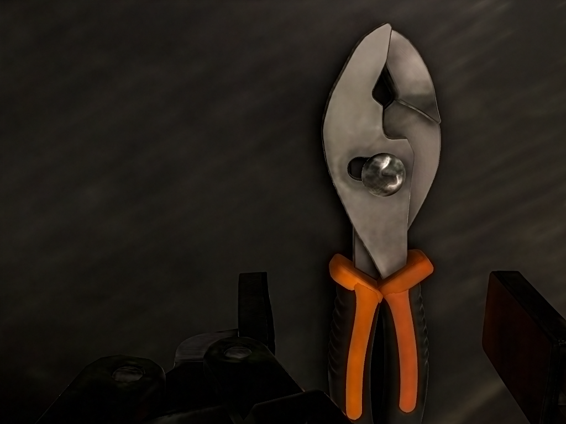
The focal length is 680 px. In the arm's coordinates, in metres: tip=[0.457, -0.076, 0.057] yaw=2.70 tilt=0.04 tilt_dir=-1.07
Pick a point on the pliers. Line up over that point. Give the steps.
Pliers: pixel (383, 190)
Where the gripper would land: (356, 250)
Gap right in the image ≈ 0.006 m
Gap up in the image ≈ 0.020 m
Image right, in the arm's axes = (cos(yaw), sin(yaw)) = (cos(2.70), sin(2.70)) = (-0.904, 0.427)
Image up, in the arm's axes = (-sin(yaw), cos(yaw)) = (-0.427, -0.904)
Move = gap right · image right + gap up · image up = 0.006 · (-0.904, 0.427) + 0.020 · (-0.427, -0.904) = (-0.014, -0.016) m
Goal = tip + move = (0.457, -0.076) + (-0.014, -0.016) = (0.443, -0.092) m
Distance to move = √((-0.014)² + (-0.016)²) = 0.021 m
Lined up to begin with (within 0.02 m)? 0.021 ≥ 0.02, so no
